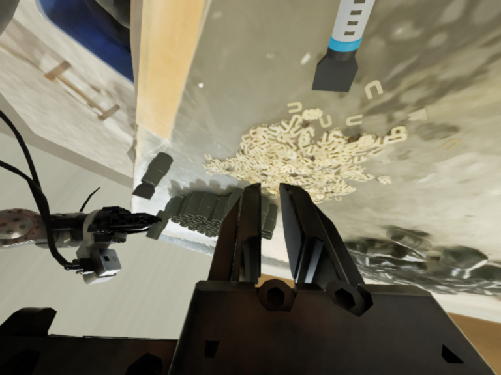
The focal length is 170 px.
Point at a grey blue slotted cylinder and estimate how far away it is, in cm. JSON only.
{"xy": [348, 27], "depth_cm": 8.1}
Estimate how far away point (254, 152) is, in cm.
18.6
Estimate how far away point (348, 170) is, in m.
0.177
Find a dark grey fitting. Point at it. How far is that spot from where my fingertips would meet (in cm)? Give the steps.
Where the fingertips would meet: at (270, 186), depth ≈ 10.5 cm
Dark grey fitting: at (159, 161), depth ≈ 23.8 cm
Forward = object depth − fingertip depth = 23.8 − 10.5 = 13.3 cm
Right of the fingertips ≈ -14.1 cm
Down from the fingertips ≈ -3.6 cm
Distance = √(forward² + right² + down²) = √(13.3² + (-14.1)² + (-3.6)²) = 19.7 cm
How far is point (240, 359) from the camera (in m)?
0.018
